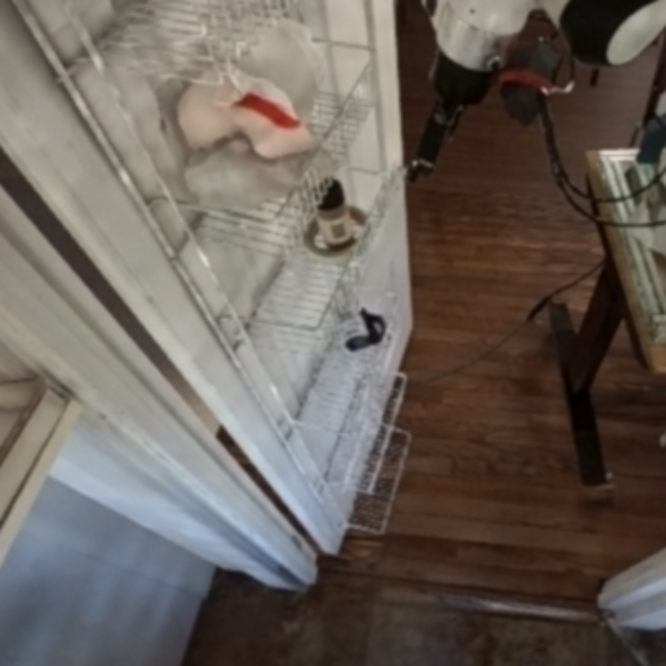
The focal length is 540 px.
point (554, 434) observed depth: 5.4 ft
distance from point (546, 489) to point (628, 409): 1.3 ft
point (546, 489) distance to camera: 5.2 ft
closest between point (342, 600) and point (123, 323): point (342, 600)
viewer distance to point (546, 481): 5.2 ft
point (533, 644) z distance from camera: 4.6 ft
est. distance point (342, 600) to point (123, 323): 4.1 ft
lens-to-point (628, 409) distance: 5.4 ft
